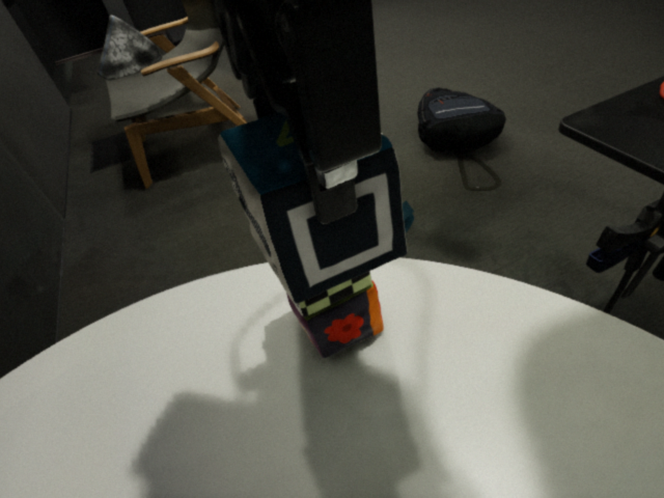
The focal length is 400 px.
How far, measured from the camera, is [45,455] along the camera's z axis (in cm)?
40.2

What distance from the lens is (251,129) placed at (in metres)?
0.232

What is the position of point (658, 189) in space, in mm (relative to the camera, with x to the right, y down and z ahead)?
(1267, -232, 1573)

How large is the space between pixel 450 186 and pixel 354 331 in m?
1.504

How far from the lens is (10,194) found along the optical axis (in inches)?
63.76

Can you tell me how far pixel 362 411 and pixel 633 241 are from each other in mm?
392

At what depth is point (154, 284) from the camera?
1617 millimetres

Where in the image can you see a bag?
(442,128)

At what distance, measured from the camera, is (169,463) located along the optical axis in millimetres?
378

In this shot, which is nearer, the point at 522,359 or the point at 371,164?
the point at 371,164

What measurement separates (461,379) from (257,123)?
30.3cm

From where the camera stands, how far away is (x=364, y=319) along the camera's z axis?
0.408 metres

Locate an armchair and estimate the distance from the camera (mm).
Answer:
[182,68], 1844 mm

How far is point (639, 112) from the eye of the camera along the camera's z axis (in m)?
0.579

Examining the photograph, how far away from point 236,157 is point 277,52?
0.219ft

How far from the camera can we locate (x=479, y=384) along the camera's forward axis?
38.5 centimetres

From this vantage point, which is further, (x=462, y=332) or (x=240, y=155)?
(x=462, y=332)

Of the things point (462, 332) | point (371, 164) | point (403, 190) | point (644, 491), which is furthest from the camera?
point (403, 190)

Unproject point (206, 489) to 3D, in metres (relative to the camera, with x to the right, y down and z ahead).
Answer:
(-0.111, 0.213, 0.357)
